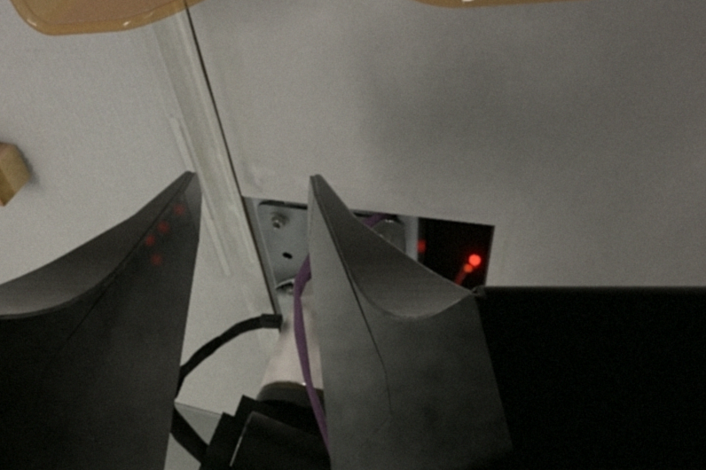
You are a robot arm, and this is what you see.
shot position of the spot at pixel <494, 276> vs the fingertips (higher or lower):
Lower.
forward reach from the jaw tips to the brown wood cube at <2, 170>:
11.7 centimeters.
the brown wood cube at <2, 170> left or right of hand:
Left.
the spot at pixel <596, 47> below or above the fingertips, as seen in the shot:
Above.
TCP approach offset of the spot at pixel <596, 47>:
6.0 centimeters.
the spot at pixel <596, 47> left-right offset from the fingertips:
Right 11.3 centimeters.
